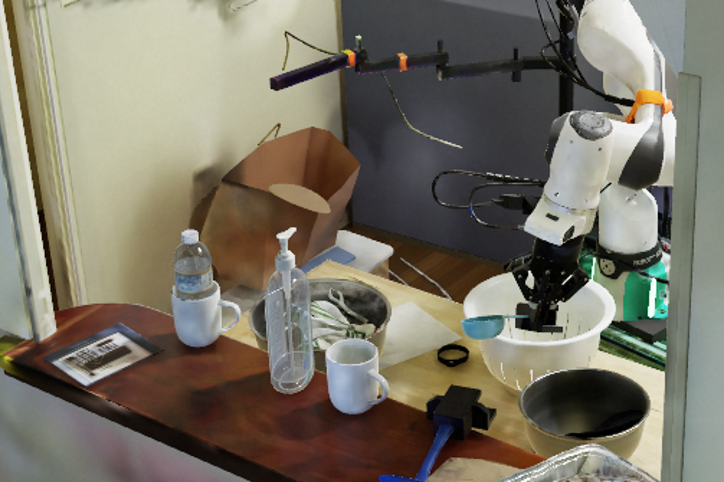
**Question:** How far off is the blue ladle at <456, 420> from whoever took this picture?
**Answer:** 262 cm

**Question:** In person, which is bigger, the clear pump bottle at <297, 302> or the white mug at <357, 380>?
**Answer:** the clear pump bottle

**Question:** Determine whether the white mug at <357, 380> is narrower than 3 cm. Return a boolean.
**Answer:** false

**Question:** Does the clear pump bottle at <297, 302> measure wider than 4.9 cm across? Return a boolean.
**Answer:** true

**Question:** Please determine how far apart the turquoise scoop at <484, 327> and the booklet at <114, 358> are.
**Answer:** 64 cm

